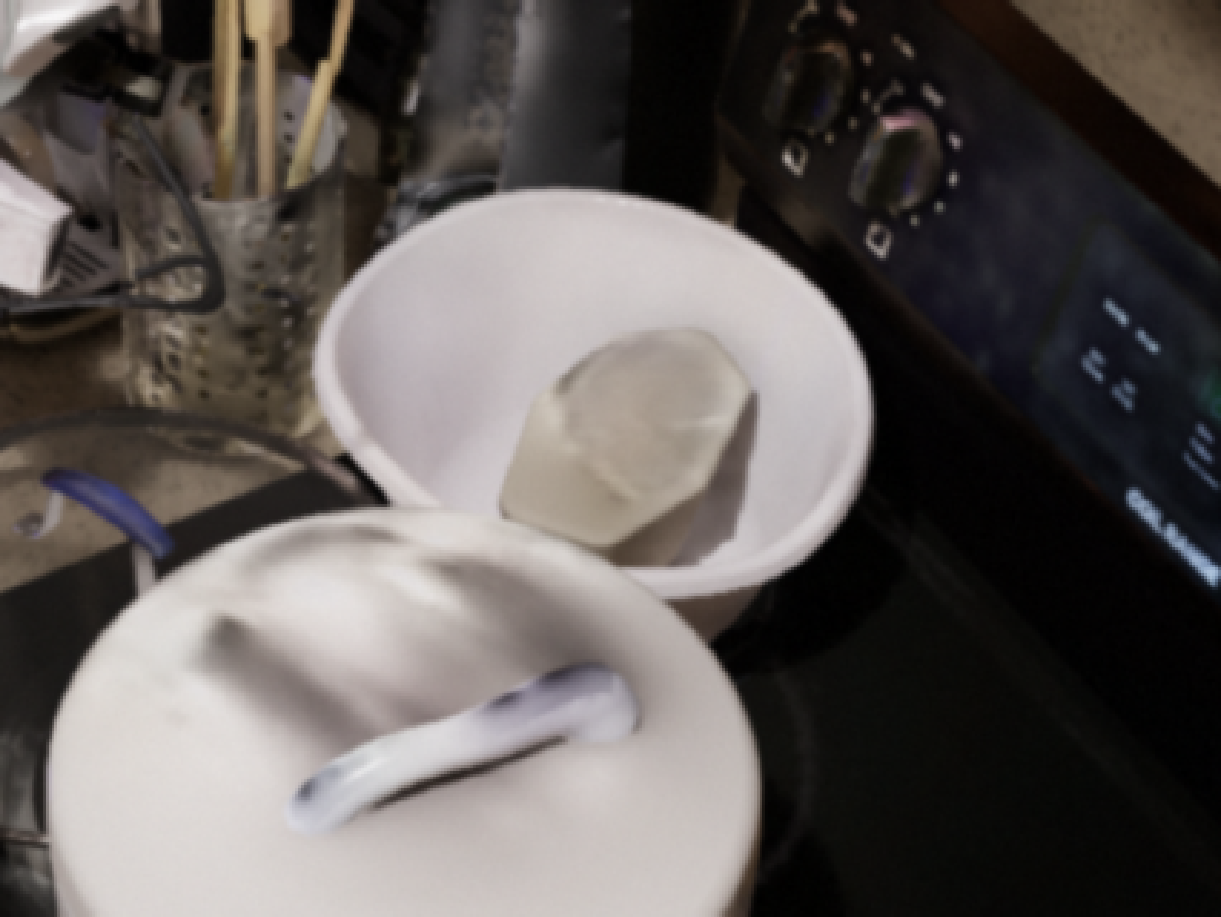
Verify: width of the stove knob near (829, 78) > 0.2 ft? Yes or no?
No.
